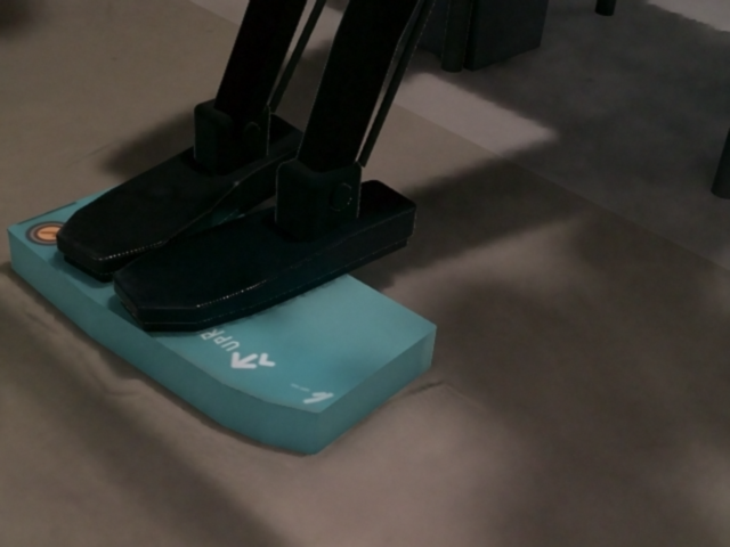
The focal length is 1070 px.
What's the distance to the spot at pixel (485, 473) from the camera position? Measure in inches. Round it. Return JSON.
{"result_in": 30}
What's the distance to the teal box near (284, 359) from the camera position? Measure in inches. Round it. Return JSON.
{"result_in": 31}
What's the distance to the spot at pixel (63, 280) from the camera position? Measure in inches. Round it. Return JSON.
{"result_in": 33}
